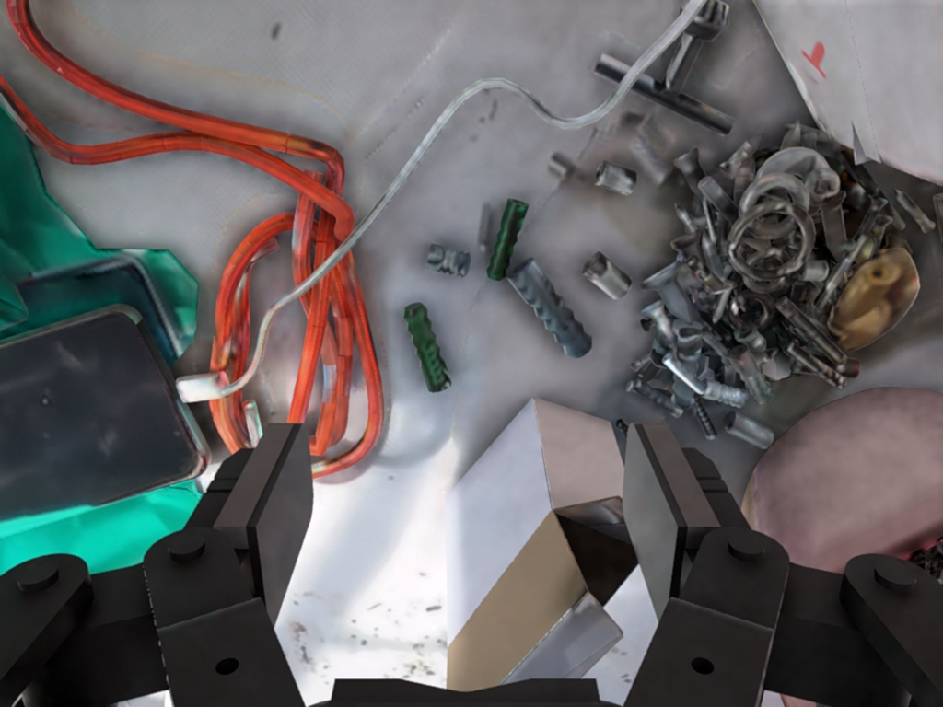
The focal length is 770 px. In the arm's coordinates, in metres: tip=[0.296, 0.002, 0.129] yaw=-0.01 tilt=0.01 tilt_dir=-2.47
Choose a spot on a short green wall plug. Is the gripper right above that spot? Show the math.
Short green wall plug: pixel (507, 239)
Going straight down, the gripper lands at: (473, 261)
Offset right in the picture ≈ 0.013 m
Offset up in the picture ≈ 0.010 m
Picture right, in the arm's axes = (cos(yaw), sin(yaw)) = (cos(-0.01), sin(-0.01)) = (1.000, -0.010)
Picture up, in the arm's axes = (-sin(yaw), cos(yaw)) = (0.010, 1.000)
Move = offset right × picture right + offset up × picture up = 0.013 × (1.000, -0.010) + 0.010 × (0.010, 1.000) = (0.013, 0.010) m
Target = tip + move = (0.296, 0.002) + (0.013, 0.010) = (0.309, 0.012) m
Distance to move = √(0.013² + 0.010²) = 0.016 m
Lined up (within 0.02 m)? 0.016 < 0.02, so yes
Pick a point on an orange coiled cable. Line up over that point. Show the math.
Orange coiled cable: pixel (333, 218)
Going straight down, the gripper lands at: (473, 261)
Offset right in the picture ≈ -0.049 m
Offset up in the picture ≈ 0.018 m
Picture right, in the arm's axes = (cos(yaw), sin(yaw)) = (cos(-0.01), sin(-0.01)) = (1.000, -0.010)
Picture up, in the arm's axes = (-sin(yaw), cos(yaw)) = (0.010, 1.000)
Move = offset right × picture right + offset up × picture up = -0.049 × (1.000, -0.010) + 0.018 × (0.010, 1.000) = (-0.049, 0.018) m
Target = tip + move = (0.296, 0.002) + (-0.049, 0.018) = (0.247, 0.020) m
Distance to move = √((-0.049)² + 0.018²) = 0.052 m
Already lined up (within 0.02 m)? 0.052 ≥ 0.02, so no
